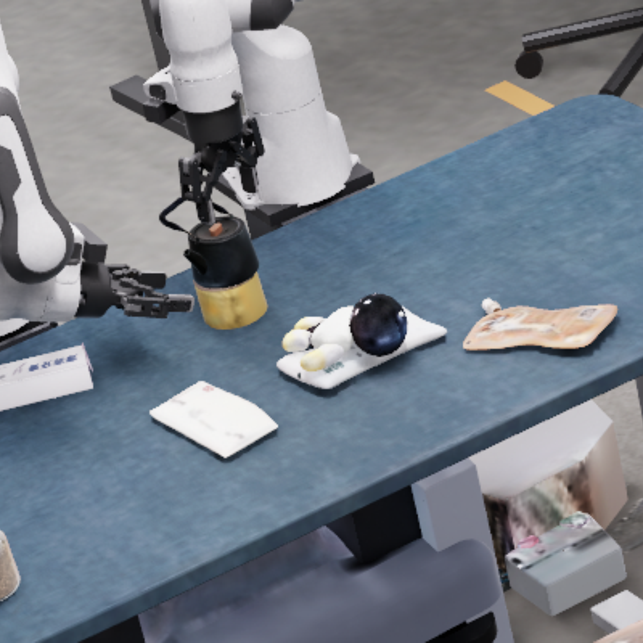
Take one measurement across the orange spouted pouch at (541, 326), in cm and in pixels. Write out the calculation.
True span ~ 18.2 cm
Edge pixels: (472, 328), (607, 325)
Apparent span = sqrt((607 - 472)**2 + (328 - 325)**2) = 135 px
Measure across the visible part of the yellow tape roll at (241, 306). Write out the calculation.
True span ~ 8.6 cm
Edge pixels: (201, 306), (265, 297)
Apparent span = sqrt((265 - 201)**2 + (306 - 297)**2) = 65 px
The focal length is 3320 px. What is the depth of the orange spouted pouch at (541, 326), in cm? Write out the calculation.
Distance from the camera = focal length * true span / apparent span = 3320 * 18.2 / 135 = 447.6 cm
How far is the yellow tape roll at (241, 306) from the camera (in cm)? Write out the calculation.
Distance from the camera = focal length * true span / apparent span = 3320 * 8.6 / 65 = 439.3 cm
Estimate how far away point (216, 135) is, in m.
4.290
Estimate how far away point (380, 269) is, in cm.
449.7
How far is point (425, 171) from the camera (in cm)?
473.4
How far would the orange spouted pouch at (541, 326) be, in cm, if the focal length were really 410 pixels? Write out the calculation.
Distance from the camera = focal length * true span / apparent span = 410 * 18.2 / 135 = 55.3 cm
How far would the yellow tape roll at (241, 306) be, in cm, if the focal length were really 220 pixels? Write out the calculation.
Distance from the camera = focal length * true span / apparent span = 220 * 8.6 / 65 = 29.1 cm
